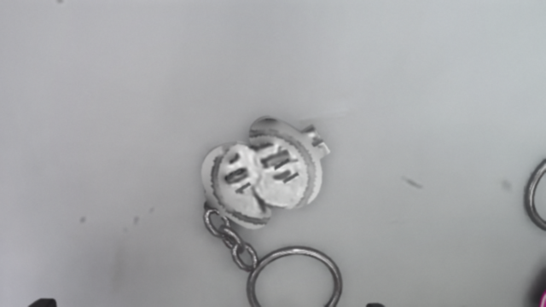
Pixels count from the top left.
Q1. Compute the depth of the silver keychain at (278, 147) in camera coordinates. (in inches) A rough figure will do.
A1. Around 6 in.

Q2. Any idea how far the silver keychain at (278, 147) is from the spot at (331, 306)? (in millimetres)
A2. Just about 57 mm.

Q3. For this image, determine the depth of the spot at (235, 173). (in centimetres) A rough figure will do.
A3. 16 cm or so.

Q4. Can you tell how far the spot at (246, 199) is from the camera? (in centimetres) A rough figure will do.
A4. It's 16 cm away.

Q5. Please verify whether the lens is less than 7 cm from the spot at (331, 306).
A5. No

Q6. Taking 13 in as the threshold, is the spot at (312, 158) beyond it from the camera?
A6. No

